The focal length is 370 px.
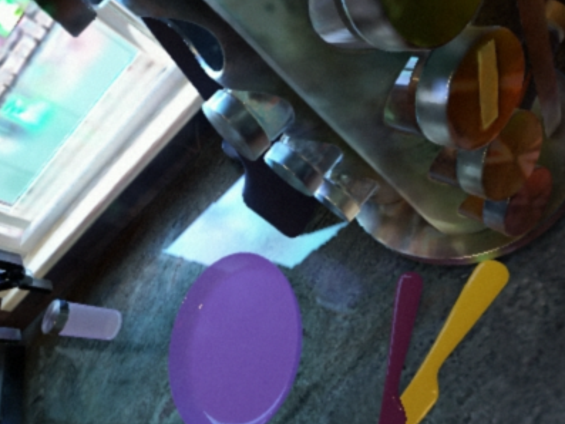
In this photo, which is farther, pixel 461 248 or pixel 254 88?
pixel 461 248

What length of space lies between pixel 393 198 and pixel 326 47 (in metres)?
0.21

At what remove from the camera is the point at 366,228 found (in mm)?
327

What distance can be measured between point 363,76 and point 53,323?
1.720 feet

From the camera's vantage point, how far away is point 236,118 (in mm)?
201

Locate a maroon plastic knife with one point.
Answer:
(409, 285)

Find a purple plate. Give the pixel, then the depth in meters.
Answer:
(212, 353), 0.423 meters

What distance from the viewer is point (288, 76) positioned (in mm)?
144

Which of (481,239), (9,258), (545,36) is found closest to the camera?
(545,36)

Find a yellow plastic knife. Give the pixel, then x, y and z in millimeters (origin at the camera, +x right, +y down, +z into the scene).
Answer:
(484,281), at (149, 51, 271)

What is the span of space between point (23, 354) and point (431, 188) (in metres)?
0.83

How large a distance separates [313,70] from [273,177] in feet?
0.78

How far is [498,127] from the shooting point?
14.5cm

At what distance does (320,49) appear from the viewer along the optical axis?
12.5 centimetres

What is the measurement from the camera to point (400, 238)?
304mm

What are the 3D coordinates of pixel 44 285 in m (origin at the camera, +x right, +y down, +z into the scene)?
(-0.304, 0.094, 0.487)

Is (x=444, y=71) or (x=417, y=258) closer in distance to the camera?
(x=444, y=71)

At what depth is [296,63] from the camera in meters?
0.13

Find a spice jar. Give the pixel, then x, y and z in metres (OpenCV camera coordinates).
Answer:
[484,67], at (0.071, -0.051, 0.127)

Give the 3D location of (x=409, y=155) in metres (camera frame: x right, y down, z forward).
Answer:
(0.063, -0.028, 0.181)

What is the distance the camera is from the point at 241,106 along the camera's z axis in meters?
0.20
